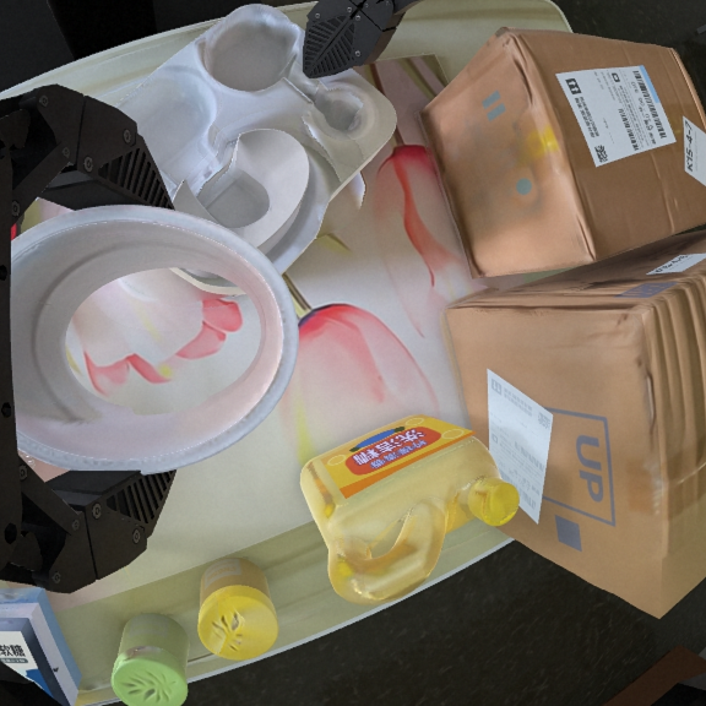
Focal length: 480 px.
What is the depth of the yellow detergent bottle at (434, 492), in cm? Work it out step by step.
True size ≈ 12.7 cm
Edge pixels: (324, 542), (496, 465)
Size in pixels = √((496 − 324)² + (542 − 465)²) = 188 px
Depth = focal length × true size ÷ size in pixels = 480 × 12.7 ÷ 188 = 32.4 cm
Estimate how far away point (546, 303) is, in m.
0.321
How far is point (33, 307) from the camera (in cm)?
18.9
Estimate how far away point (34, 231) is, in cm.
13.7
